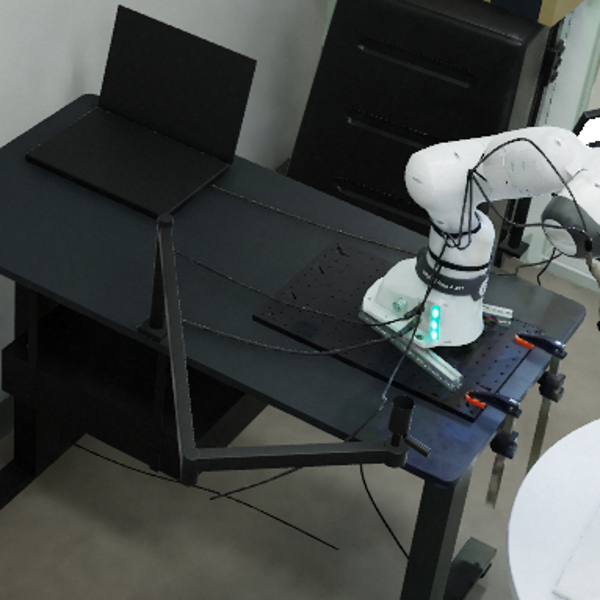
How far is the point at (124, 47) from me, looking through this camera in cm? Write numbers in words.
Three hundred forty-two centimetres
Nearer to camera: the laptop at (166, 155), or the point at (351, 126)?
The laptop at (166, 155)
distance from camera to the point at (502, 555) in cm? Write numbers in words.
Three hundred eighty-two centimetres
